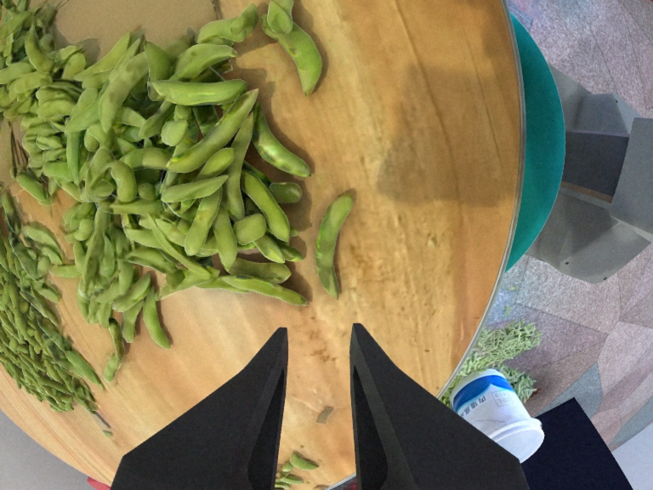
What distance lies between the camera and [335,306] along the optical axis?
0.216 m

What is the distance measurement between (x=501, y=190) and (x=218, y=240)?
18.0 centimetres

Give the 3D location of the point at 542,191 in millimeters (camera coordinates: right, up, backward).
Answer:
(240, 59, -288)

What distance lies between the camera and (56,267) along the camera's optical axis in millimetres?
210

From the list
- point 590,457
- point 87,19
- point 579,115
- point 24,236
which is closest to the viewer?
point 87,19

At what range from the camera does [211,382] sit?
25.0 centimetres

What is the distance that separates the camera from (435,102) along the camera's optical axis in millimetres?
167

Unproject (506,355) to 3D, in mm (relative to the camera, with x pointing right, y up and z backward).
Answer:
(738, -452, -1083)

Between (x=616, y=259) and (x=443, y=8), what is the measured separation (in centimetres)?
78.3

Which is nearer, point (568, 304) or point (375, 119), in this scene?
point (375, 119)

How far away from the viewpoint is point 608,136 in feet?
1.151

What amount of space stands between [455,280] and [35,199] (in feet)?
1.203

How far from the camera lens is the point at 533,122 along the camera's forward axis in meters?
0.285

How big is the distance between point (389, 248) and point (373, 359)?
128 mm

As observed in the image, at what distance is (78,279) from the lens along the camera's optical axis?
22.3 centimetres

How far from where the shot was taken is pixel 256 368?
0.247ft

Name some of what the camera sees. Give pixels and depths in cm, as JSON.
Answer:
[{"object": "long pod", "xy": [215, 136], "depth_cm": 15.3}, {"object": "green bean pod", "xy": [281, 11], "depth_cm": 13.5}]

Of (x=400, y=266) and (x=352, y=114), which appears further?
(x=400, y=266)
